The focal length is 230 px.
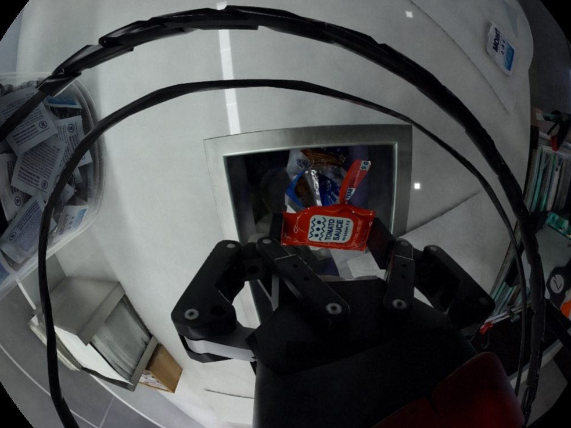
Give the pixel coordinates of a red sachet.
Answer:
(351,230)

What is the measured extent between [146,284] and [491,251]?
0.48 metres

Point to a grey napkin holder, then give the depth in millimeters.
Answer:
[95, 304], 214 millimeters

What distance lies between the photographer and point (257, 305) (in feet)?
0.86

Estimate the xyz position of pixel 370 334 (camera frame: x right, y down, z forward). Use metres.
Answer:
(0.030, 0.042, 0.068)

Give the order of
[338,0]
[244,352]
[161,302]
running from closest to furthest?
[244,352], [338,0], [161,302]

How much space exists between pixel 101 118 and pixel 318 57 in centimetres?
22.7

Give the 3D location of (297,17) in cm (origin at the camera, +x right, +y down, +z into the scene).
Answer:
(0.3, -5.2, 4.5)

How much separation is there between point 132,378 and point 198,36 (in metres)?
0.44

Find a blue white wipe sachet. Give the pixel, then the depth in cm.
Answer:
(489, 53), 12.6 cm

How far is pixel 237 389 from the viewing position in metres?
0.38

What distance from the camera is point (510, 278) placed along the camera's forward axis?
312mm

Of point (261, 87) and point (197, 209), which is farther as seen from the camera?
point (197, 209)

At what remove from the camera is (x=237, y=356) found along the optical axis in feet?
0.23

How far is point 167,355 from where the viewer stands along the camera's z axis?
32.1cm

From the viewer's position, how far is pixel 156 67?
15.7 cm

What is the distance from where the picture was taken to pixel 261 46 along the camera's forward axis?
0.15 meters

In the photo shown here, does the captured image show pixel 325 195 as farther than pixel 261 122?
Yes

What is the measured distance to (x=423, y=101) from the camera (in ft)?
0.54

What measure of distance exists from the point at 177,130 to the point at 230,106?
2.17 inches
